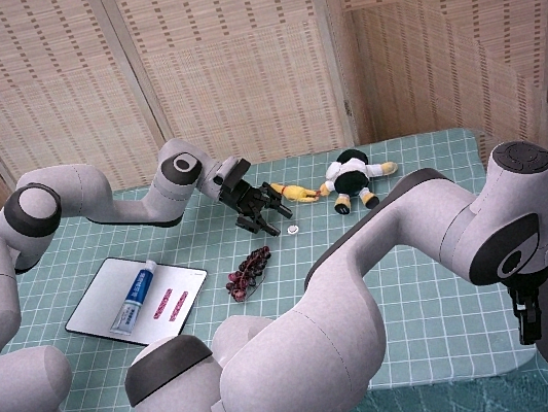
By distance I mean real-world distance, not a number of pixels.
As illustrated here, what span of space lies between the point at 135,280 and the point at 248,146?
1.586ft

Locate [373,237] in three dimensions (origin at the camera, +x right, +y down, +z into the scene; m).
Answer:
(0.120, 0.038, 0.853)

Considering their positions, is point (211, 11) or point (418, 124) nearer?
point (211, 11)

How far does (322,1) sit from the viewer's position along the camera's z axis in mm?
1608

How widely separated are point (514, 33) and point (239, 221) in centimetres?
78.6

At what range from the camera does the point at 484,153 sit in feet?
6.375

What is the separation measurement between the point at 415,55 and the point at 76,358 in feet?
3.510

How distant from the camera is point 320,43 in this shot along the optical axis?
5.547 feet

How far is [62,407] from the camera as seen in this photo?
5.043ft

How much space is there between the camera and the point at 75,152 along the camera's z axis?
191.8cm

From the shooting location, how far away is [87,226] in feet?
6.317

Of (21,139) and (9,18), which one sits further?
(21,139)

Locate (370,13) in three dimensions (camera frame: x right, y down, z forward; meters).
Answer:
(0.223, -0.442, 1.633)

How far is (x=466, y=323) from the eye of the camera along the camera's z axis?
144.1cm

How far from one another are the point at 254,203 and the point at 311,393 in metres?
1.033

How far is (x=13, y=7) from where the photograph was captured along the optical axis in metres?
1.613

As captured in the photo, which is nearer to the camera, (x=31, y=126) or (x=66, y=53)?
(x=66, y=53)
